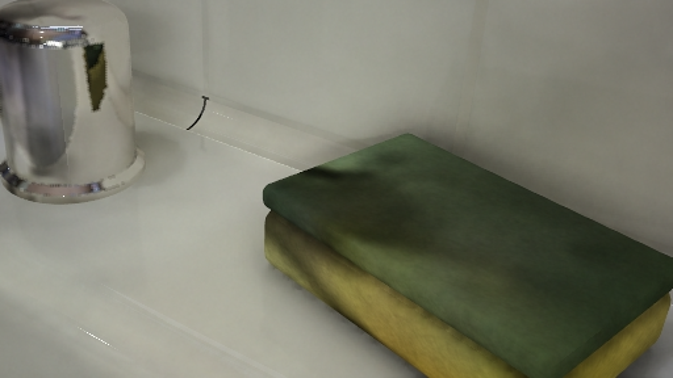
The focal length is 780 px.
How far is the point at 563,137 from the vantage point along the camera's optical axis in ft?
0.802

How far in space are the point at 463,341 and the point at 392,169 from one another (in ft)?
0.228

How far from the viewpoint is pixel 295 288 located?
0.230 m

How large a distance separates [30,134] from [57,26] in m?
0.037

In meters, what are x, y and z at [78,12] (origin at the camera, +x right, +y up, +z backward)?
(-0.082, 0.056, -0.250)

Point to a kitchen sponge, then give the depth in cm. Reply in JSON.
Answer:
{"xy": [368, 223], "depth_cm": 21.0}

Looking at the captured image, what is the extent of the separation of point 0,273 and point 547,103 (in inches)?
6.85

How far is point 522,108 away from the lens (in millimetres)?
248

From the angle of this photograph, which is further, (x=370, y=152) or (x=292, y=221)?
(x=370, y=152)

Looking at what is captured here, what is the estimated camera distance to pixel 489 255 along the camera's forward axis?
7.91 inches

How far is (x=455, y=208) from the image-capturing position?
0.221 meters

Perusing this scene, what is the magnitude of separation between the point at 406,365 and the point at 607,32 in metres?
0.111

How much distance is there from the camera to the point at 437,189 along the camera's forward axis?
0.753ft

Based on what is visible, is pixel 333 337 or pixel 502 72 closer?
pixel 333 337

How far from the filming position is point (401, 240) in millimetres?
204

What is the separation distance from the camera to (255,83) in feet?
0.995

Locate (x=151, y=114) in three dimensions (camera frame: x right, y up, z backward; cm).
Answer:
(-7.7, 3.1, -32.7)

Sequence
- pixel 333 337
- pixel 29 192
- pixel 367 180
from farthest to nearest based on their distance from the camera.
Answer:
1. pixel 29 192
2. pixel 367 180
3. pixel 333 337
